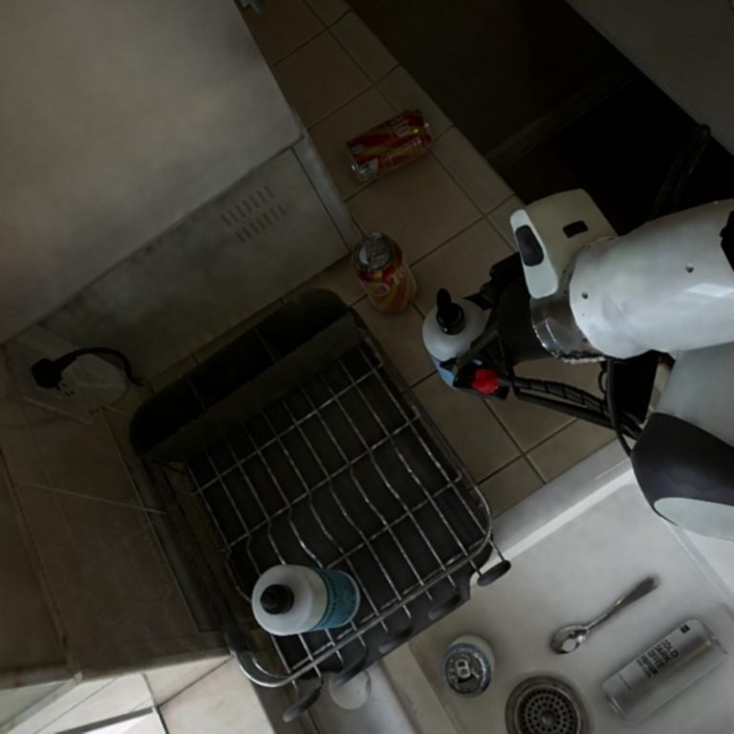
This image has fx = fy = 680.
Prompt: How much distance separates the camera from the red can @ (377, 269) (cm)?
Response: 83.6 cm

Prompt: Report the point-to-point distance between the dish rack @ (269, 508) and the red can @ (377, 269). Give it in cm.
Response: 33.3 cm

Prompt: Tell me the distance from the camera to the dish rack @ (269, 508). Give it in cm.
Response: 86.8 cm

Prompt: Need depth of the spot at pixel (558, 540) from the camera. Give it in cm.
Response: 97.8 cm

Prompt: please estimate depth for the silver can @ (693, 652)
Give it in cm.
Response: 84.7 cm

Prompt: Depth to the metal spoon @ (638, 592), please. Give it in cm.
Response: 92.8 cm

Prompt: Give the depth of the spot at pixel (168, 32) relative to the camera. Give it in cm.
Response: 47.5 cm

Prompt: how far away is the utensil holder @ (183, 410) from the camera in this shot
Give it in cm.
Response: 86.0 cm

